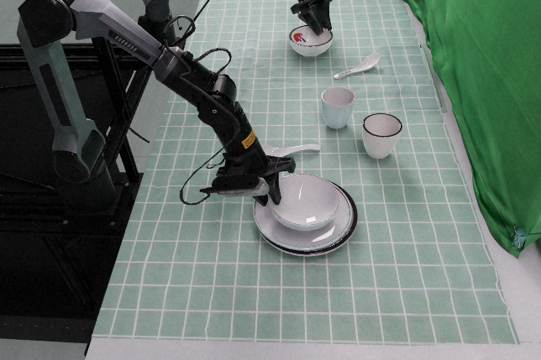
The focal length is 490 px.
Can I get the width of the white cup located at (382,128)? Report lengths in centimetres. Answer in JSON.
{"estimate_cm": 7.2}
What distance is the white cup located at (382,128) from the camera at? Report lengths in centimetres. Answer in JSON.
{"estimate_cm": 100.4}
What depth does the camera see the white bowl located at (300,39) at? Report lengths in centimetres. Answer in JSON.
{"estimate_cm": 130.2}
